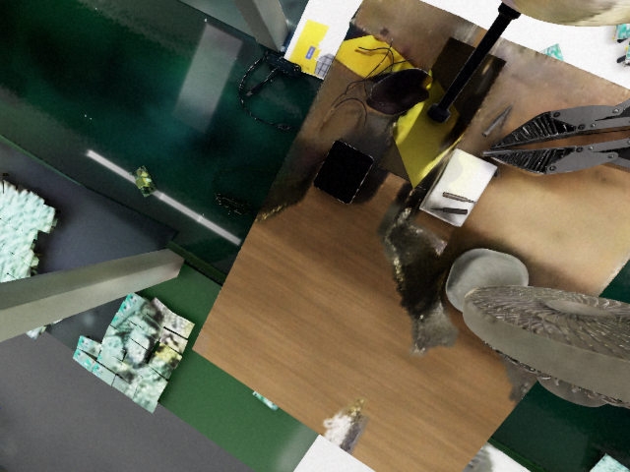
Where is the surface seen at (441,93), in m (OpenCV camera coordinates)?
(0.165, -0.186, 0.312)

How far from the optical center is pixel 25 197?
1.771 ft

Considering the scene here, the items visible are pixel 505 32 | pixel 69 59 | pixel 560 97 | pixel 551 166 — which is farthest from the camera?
pixel 69 59

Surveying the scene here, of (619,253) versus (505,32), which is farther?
(505,32)

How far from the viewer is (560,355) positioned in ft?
0.519

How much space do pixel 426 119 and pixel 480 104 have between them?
67mm

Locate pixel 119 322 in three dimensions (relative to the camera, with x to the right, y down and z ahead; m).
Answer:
(-0.441, 0.195, 0.540)

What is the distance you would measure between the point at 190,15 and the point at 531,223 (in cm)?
67.4

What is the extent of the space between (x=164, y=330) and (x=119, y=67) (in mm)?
560

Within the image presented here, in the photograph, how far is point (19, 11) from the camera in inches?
20.40

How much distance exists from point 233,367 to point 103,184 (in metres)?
0.487

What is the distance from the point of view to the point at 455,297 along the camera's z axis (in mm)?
332

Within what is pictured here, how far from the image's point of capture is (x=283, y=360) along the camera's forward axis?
40.1 cm

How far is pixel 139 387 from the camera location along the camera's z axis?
0.550 meters

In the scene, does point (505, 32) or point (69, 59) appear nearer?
point (505, 32)

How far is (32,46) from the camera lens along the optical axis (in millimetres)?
522

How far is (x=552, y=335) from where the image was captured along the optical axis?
19.0cm
